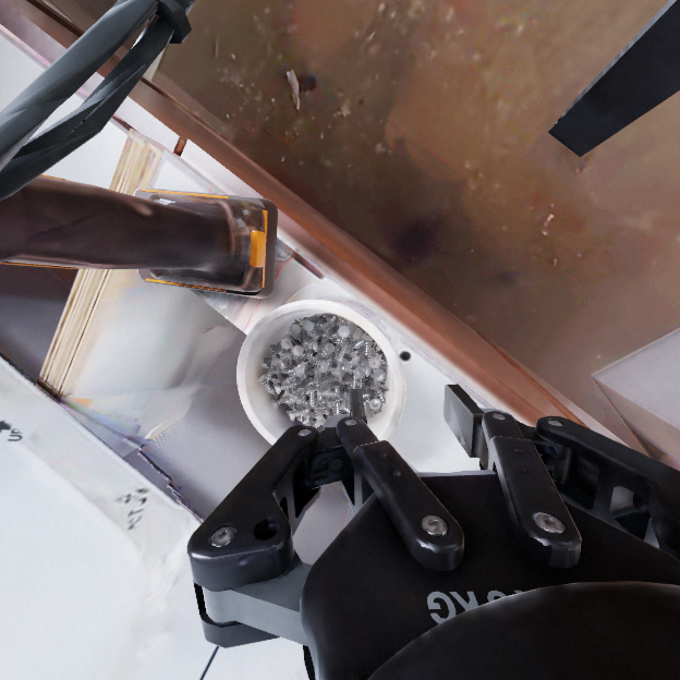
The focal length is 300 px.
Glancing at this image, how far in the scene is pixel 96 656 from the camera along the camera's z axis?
194mm

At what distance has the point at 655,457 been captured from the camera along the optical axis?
2.945 ft

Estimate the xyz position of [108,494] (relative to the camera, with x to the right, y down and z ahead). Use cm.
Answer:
(-20.7, 13.8, 26.8)

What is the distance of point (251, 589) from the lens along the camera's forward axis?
0.218ft

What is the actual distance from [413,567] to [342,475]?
0.179 ft

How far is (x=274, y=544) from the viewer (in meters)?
0.067

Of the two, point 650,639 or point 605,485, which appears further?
point 605,485

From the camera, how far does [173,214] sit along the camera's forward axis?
0.149 m

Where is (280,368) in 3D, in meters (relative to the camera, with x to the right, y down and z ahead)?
(-0.043, 0.021, 0.215)

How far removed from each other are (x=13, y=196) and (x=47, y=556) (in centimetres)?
25.8

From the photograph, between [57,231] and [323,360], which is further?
[323,360]

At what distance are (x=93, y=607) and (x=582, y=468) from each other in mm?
315

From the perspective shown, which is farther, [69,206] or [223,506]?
[69,206]

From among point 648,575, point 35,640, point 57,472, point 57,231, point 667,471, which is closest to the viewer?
point 648,575

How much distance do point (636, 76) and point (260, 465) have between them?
2.925 ft

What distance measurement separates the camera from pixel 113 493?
10.67 inches

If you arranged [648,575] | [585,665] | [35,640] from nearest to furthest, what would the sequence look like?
[585,665] → [648,575] → [35,640]

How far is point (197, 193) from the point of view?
0.211m

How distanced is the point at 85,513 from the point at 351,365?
10.12 inches

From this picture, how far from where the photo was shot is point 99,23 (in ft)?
0.208

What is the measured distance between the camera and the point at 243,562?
0.065 meters

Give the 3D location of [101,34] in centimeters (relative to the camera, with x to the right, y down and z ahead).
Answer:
(-5.1, -6.5, 6.4)

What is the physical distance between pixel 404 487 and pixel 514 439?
0.045 m
